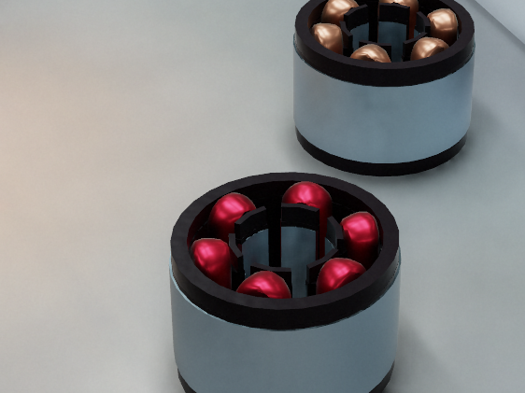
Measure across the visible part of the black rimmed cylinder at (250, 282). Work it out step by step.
True size ≈ 3.4 cm
Endpoints: (170, 282), (400, 282)
Size in the image = 400 − 170 = 230 px
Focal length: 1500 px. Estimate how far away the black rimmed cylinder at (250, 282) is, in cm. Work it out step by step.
Depth = focal length × true size ÷ size in the image = 1500 × 3.4 ÷ 230 = 22.2 cm
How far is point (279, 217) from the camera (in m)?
0.25
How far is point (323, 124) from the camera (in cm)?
28.5
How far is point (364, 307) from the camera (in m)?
0.22
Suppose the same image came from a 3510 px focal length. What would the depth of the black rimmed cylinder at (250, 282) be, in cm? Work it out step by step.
Depth = focal length × true size ÷ size in the image = 3510 × 3.4 ÷ 230 = 51.9 cm
